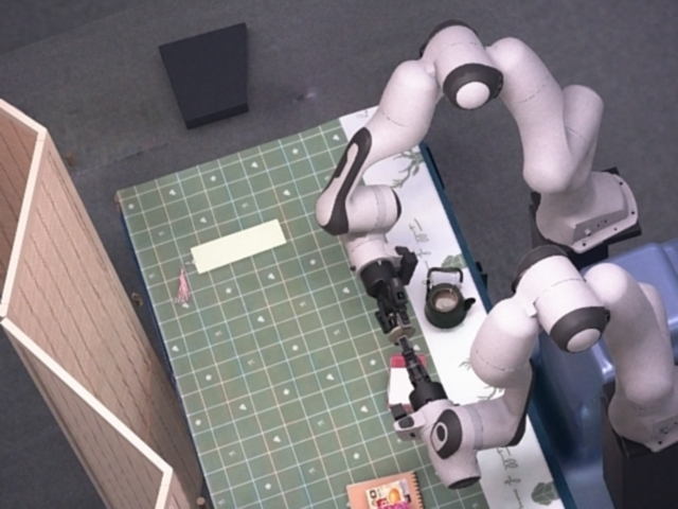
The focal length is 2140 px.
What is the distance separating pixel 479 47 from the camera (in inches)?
167.75

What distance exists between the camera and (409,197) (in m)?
4.864

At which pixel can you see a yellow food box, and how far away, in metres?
(375,496), 4.496 metres

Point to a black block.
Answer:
(190, 63)

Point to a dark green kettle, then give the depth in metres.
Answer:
(439, 315), 4.643 metres

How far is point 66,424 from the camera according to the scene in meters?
4.097

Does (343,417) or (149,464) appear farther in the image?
(343,417)

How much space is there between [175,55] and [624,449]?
2062 millimetres

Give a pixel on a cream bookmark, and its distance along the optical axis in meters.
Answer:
[238, 241], 4.861 meters

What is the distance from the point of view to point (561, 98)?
14.332ft

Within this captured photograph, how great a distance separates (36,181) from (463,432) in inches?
38.11

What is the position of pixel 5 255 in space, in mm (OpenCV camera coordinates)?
(-749, 1, 4807)

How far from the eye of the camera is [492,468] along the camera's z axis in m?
4.527

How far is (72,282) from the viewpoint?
4158 millimetres

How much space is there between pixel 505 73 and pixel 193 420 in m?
1.050

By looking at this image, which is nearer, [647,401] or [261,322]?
[647,401]

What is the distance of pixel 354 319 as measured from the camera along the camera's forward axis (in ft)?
15.530

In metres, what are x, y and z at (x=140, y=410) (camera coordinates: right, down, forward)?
(-0.438, 0.345, 4.721)

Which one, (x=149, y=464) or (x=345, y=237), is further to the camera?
(x=345, y=237)

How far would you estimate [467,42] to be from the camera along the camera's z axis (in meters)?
4.253

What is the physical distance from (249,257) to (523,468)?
0.808 metres
